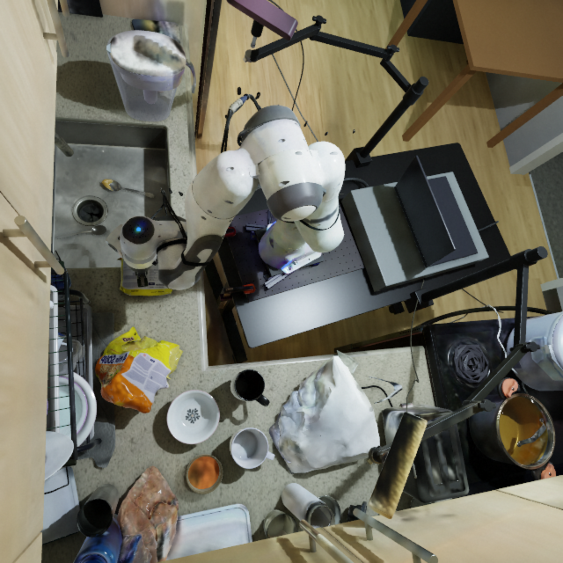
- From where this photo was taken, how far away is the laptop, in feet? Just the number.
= 4.5
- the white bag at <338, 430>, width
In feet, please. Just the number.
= 1.1
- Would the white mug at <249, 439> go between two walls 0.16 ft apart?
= No.
